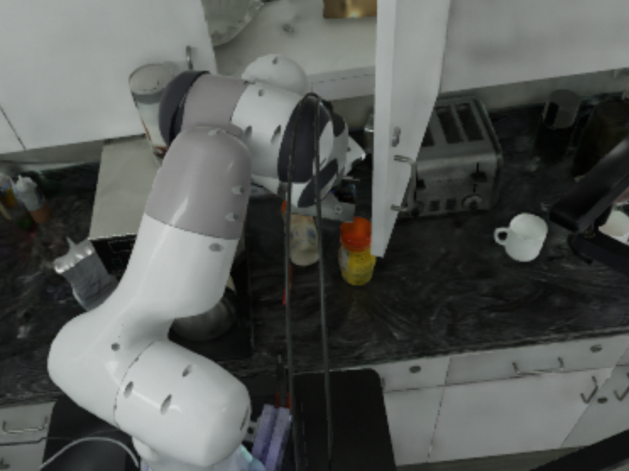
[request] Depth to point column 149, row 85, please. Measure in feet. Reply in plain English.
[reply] In camera coordinates, point column 149, row 85 has a depth of 3.1 feet.
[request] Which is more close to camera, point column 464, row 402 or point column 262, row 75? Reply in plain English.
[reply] In the depth comparison of point column 464, row 402 and point column 262, row 75, the closer one is point column 262, row 75.
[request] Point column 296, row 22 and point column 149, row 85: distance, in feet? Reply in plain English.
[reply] As the crow flies, point column 296, row 22 to point column 149, row 85 is 1.3 feet.
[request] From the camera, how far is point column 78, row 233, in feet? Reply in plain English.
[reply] The z-distance from the camera to point column 78, row 233 is 5.2 feet.
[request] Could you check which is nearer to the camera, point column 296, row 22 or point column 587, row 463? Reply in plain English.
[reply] Between point column 296, row 22 and point column 587, row 463, the one closer to the camera is point column 587, row 463.
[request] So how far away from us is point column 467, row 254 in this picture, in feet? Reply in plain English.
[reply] Looking through the camera, point column 467, row 254 is about 4.9 feet away.
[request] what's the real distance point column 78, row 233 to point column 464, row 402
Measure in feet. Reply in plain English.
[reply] The estimated distance from point column 464, row 402 to point column 78, row 233 is 3.6 feet.
